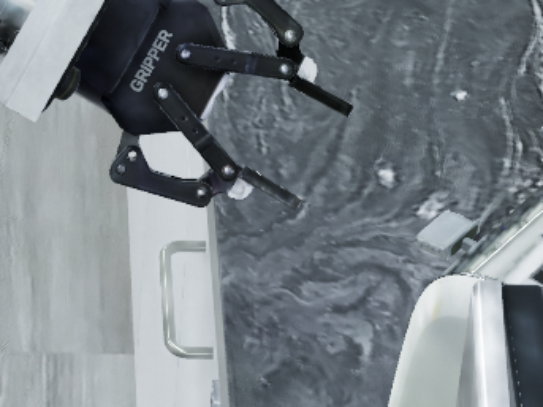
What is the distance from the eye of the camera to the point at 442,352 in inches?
70.01

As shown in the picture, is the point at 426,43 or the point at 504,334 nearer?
the point at 504,334

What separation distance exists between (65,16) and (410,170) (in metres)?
0.30

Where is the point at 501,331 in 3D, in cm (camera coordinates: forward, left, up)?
(146.9, -9.5, -5.3)

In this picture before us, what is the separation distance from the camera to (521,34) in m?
2.22

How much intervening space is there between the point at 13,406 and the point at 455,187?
1.17 metres

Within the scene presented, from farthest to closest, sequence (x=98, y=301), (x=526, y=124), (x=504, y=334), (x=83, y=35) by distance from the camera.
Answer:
(x=98, y=301), (x=526, y=124), (x=83, y=35), (x=504, y=334)

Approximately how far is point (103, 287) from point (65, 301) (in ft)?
0.14

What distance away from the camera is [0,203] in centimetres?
342.1

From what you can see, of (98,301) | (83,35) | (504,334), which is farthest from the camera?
(98,301)

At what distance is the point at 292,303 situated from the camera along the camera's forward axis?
2006 millimetres

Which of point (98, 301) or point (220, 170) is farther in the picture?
point (98, 301)

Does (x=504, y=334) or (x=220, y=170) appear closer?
(x=504, y=334)

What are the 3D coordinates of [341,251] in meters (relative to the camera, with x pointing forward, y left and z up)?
(2.045, -0.040, -0.027)

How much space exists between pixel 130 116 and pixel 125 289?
4.430ft

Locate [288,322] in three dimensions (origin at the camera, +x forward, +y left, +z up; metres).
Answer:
(1.993, -0.010, -0.067)

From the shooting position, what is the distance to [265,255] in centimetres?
203.7

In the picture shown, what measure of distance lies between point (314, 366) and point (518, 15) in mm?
367

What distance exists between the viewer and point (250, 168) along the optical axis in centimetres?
201.1

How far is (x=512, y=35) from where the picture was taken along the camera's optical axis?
2.22 meters

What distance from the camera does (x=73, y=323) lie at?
329.2cm

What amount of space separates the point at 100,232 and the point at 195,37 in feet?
4.65

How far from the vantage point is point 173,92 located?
1.99m
